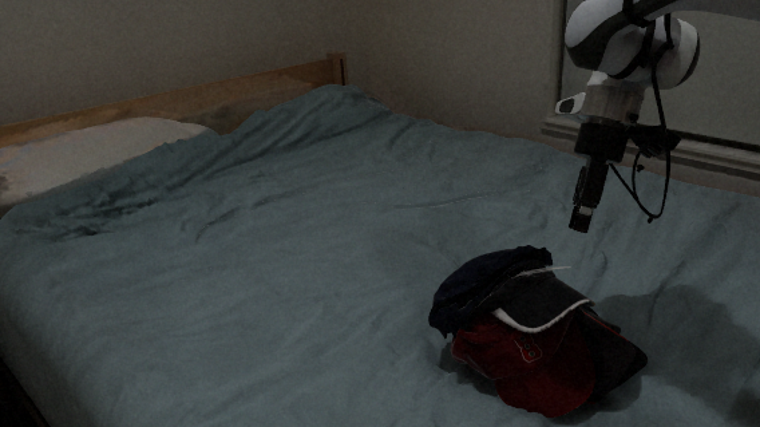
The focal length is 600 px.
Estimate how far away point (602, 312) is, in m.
1.109
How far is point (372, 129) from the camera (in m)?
2.137
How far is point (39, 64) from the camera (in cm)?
191.7
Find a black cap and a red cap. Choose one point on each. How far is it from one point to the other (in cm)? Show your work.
Black cap: at (509, 301), depth ≈ 91.0 cm
Red cap: at (515, 359), depth ≈ 88.0 cm
Difference in the image plane ≈ 8.1 cm
Depth difference = 91.0 - 88.0 = 3.0 cm
Straight-line distance = sqrt(difference in the image plane^2 + depth difference^2) = sqrt(8.1^2 + 3.0^2) = 8.6 cm
